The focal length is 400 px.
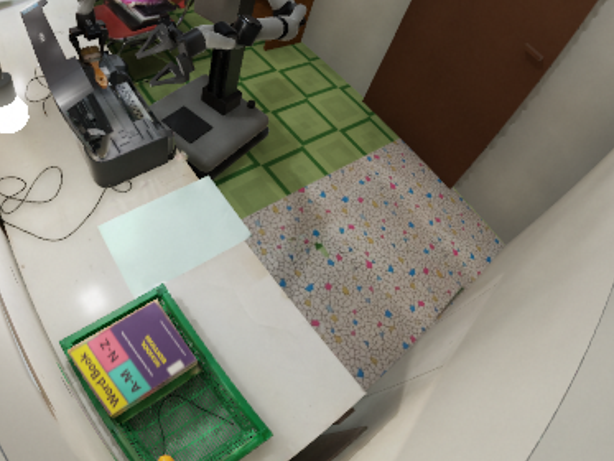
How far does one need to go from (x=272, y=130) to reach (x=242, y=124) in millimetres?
336

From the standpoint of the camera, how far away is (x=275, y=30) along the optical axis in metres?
0.932

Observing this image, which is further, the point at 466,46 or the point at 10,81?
the point at 466,46

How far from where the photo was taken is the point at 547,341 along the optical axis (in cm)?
57.0

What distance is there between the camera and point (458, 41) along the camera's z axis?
1.806 m

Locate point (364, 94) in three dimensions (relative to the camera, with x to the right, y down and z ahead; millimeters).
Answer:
(380, -883, 2520)

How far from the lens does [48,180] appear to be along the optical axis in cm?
90.0

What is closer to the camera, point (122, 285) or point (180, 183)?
point (122, 285)

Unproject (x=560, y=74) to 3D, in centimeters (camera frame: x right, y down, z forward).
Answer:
(117.9, -69.9, 151.8)

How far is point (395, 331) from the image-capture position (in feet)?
5.712

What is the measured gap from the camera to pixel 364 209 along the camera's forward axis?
80.71 inches

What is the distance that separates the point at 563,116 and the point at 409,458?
5.648ft

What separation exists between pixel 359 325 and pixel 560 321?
3.834 ft

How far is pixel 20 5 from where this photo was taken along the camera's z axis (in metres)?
1.220

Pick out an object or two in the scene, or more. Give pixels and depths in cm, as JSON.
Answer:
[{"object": "green plastic tray", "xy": [160, 292], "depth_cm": 80.2}, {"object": "light blue sheet", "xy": [163, 234], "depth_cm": 92.4}, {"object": "orange handled paint brush", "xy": [93, 55], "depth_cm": 97.7}, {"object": "dictionary", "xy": [132, 361], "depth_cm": 69.2}]

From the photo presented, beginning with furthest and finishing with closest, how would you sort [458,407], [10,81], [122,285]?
[122,285] > [458,407] > [10,81]

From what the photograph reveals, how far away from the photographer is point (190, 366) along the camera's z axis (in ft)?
2.402

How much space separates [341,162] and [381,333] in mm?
954
